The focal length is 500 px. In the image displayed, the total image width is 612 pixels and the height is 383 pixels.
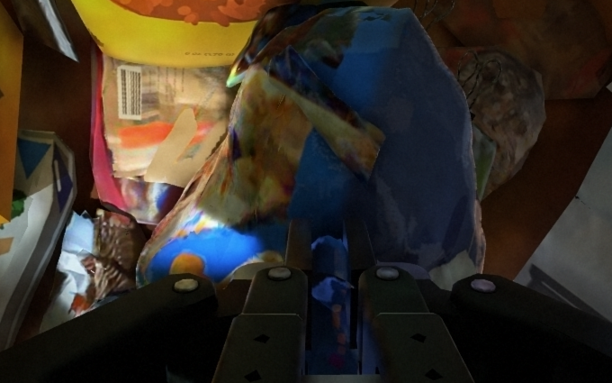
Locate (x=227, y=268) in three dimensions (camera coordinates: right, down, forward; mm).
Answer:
(-28, 27, 181)

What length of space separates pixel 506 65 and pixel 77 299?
27.0 cm

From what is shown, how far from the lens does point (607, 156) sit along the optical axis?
9.9 cm

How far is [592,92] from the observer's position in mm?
344

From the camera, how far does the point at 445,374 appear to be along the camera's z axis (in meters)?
0.068

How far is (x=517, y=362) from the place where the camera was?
10.1 centimetres

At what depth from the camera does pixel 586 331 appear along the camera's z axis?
8.4 cm

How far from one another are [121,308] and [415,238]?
0.326 feet

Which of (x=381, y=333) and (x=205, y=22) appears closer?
(x=381, y=333)

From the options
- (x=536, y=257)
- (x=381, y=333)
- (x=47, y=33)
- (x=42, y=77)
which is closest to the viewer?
(x=381, y=333)

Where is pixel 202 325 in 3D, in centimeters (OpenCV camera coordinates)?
(-2.0, 2.6, 9.9)

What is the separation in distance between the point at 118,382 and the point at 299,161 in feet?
0.299

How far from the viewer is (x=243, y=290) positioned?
0.363 feet

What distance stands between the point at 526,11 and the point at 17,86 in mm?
311

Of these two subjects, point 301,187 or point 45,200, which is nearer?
point 301,187

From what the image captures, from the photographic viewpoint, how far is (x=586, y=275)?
0.130 metres

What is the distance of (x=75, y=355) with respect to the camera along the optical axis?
8.0 cm
